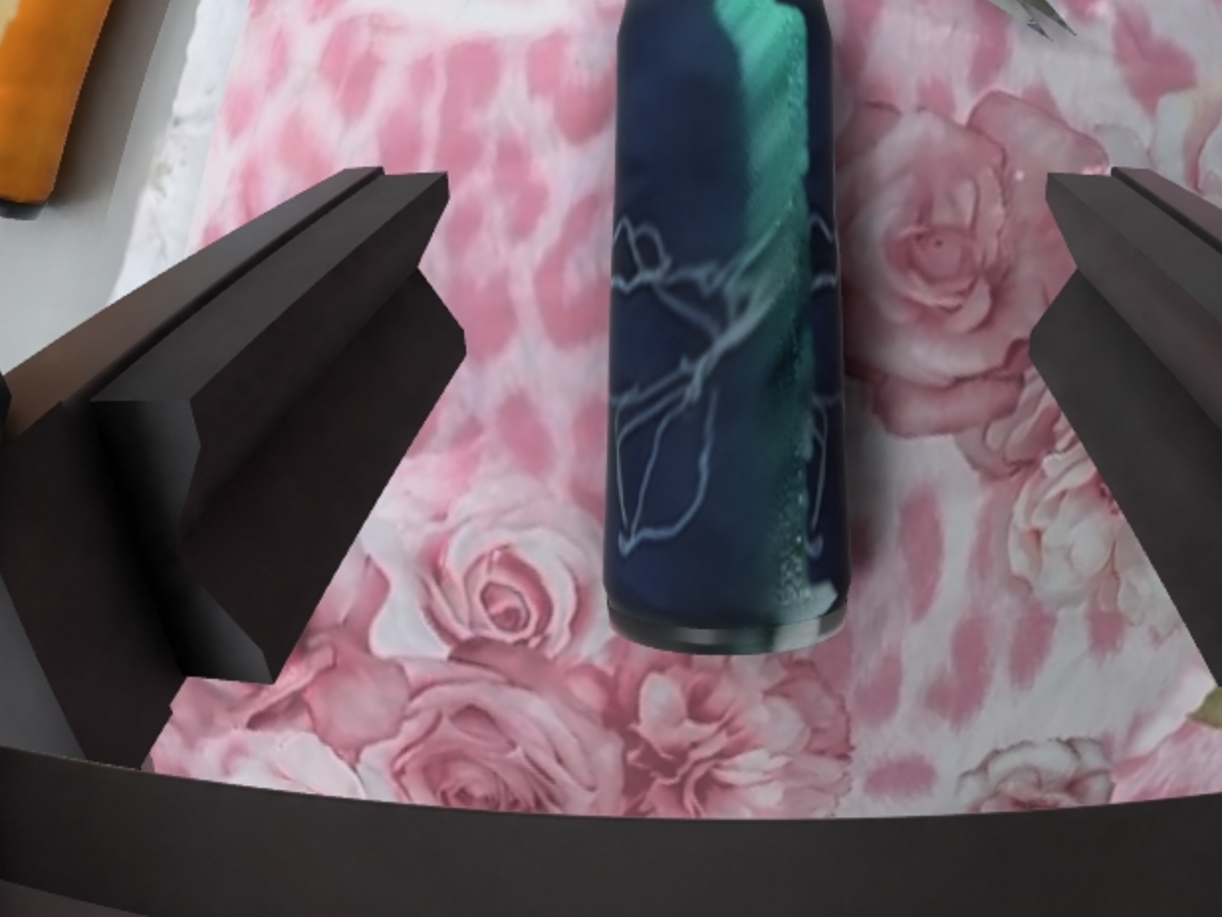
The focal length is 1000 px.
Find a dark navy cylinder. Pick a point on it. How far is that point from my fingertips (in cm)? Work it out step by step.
Where the fingertips would meet: pixel (747, 242), depth ≈ 11.0 cm
Dark navy cylinder: pixel (729, 330), depth ≈ 14.0 cm
Forward = object depth − fingertip depth = 14.0 − 11.0 = 3.0 cm
Right of the fingertips ≈ -0.2 cm
Down from the fingertips ≈ 0.7 cm
Distance = √(forward² + right² + down²) = √(3.0² + (-0.2)² + 0.7²) = 3.1 cm
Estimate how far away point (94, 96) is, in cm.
17.5
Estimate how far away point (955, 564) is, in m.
0.180
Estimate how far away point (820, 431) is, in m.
0.147
